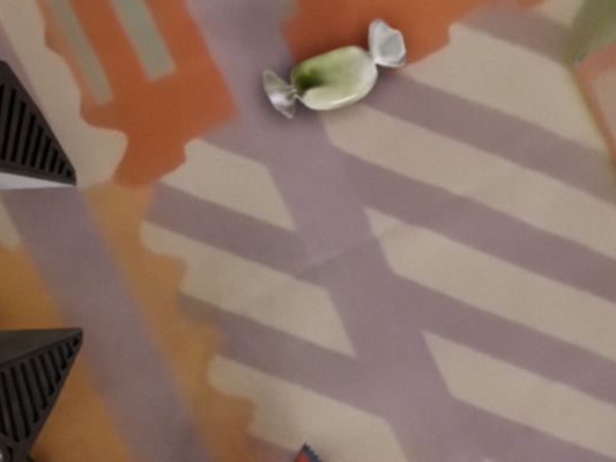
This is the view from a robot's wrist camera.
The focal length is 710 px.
what depth is the twist wrapped candy seen at <336, 82> at
Measure in centimetres. No need to be exact. Reply in plain English.
I'd estimate 24 cm.

What distance is there between the spot at <601, 298> and the twist wrapped candy seen at <336, 82> (centimetres)? No need to be exact. Reply in plain English.
Just about 13 cm.

How far from the camera would you say the spot at <178, 430> is (centimetres)? No need to be exact. Reply in plain English.
Approximately 25 cm.

How far away does the spot at <447, 49> sit from the point where this was shot (centimetres)? No need to be exact. Reply in plain English.
Estimated at 26 cm.

What depth does the camera see the spot at <304, 265> at (centimetres)? No need to be exact. Reply in plain English.
Looks like 26 cm.

How far does the camera sit from the spot at <225, 39> (centimetres)? No need to be exact. Reply in plain English.
I'd estimate 25 cm.

